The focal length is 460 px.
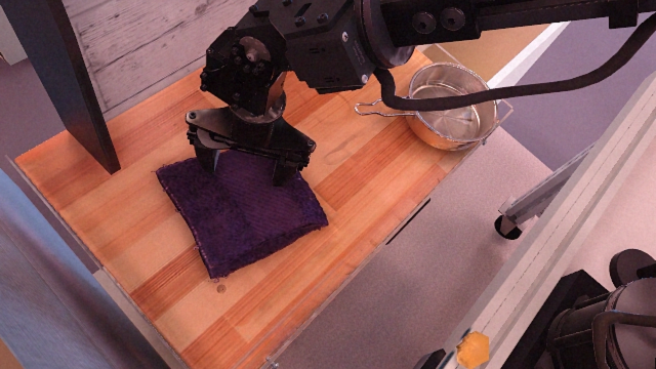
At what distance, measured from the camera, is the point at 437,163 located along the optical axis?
45.9cm

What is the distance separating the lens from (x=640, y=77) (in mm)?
1379

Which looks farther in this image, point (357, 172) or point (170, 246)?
point (357, 172)

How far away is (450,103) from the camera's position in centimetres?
21.2

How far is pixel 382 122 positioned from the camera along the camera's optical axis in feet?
1.536

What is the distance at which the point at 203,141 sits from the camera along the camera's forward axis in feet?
1.130

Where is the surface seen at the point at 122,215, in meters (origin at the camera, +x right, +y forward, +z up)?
(-0.168, 0.374, -0.026)

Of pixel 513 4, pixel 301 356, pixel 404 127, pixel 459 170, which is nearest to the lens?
pixel 513 4

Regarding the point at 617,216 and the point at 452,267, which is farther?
the point at 452,267

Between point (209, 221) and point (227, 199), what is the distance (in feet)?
0.080

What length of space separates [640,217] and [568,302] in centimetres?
20.2

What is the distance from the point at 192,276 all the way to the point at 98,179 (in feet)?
0.379

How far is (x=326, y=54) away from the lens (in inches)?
7.83

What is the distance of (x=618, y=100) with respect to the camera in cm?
131.5

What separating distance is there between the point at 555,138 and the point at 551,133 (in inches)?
0.64

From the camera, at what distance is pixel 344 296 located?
0.907 meters

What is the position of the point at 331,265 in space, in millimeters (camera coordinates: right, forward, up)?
(3, 390, -69)

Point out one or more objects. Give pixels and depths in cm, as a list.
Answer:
- purple folded cloth [238, 217]: 38.1 cm
